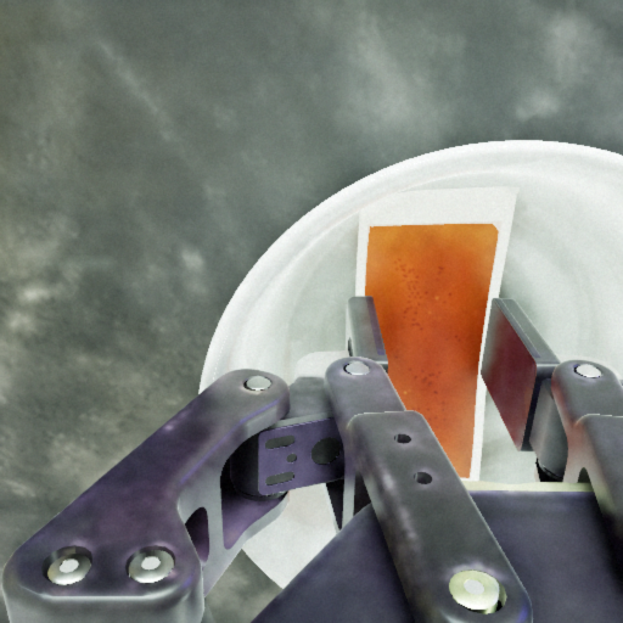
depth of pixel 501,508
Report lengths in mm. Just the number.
92

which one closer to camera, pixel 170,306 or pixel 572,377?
pixel 572,377

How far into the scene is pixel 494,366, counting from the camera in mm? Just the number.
160

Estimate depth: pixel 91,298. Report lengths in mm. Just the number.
177

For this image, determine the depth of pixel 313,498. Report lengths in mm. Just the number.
168

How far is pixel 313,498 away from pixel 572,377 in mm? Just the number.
76

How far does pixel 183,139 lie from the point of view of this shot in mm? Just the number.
160

